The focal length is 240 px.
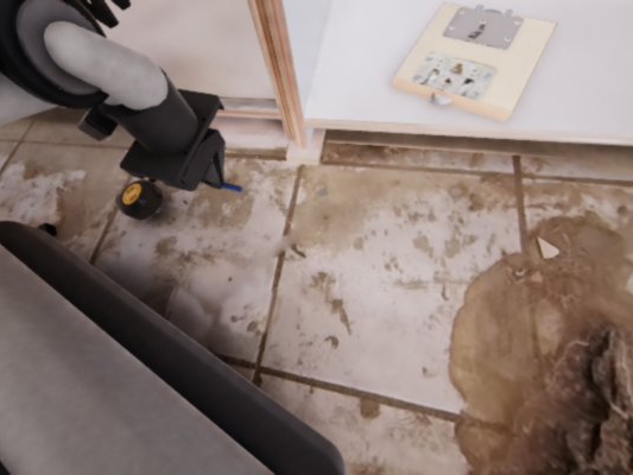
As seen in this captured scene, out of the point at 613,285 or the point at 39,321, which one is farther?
the point at 613,285

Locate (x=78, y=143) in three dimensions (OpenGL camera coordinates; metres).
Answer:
(-0.471, 0.186, -0.447)

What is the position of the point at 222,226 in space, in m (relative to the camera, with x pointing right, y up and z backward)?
(-0.146, 0.017, -0.360)

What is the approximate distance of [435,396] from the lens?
0.27 m

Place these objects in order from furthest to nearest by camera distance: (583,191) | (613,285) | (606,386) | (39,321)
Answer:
(583,191) > (613,285) > (606,386) > (39,321)

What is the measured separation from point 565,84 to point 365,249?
0.29 m

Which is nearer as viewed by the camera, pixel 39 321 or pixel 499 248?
pixel 39 321

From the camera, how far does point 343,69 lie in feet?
1.11

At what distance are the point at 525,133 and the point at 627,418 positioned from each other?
11.78 inches

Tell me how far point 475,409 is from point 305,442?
191mm

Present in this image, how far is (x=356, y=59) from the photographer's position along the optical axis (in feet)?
1.12

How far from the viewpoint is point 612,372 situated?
26.5 cm

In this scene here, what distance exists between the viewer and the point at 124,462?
0.11 meters

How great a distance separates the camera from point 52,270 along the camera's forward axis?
23.8 cm

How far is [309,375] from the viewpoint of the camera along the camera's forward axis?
0.936 ft

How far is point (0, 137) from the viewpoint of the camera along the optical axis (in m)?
0.47

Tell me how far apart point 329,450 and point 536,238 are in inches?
13.15
